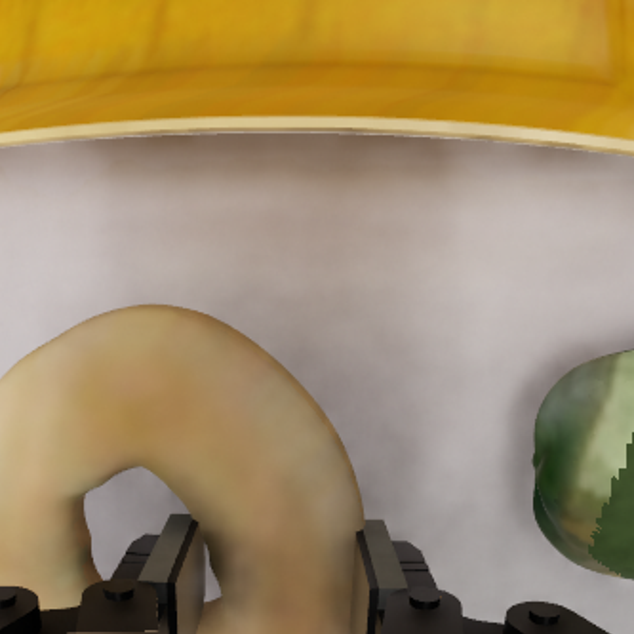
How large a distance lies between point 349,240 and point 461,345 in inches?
1.69

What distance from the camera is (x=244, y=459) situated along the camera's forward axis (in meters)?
0.135

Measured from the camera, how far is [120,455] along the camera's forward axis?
13.9 cm

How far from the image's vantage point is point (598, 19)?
18.5cm

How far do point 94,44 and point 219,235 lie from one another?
0.237 feet

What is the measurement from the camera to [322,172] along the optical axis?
0.661ft

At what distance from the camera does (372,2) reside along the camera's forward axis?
193 mm

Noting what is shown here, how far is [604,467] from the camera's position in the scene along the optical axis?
14.9cm

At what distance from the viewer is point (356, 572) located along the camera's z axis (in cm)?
13.3

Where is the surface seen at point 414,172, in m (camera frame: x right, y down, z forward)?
(0.027, -0.041, 0.198)

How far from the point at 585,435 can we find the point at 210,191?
0.401 ft

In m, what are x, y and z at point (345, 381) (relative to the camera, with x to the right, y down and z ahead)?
(0.008, 0.018, 0.205)

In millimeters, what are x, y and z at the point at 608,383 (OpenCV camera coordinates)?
(67, 14, 158)

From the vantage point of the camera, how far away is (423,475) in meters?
0.204

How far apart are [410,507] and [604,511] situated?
0.227 ft

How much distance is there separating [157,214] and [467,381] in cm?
10.2

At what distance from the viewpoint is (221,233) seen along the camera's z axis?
20.7 cm
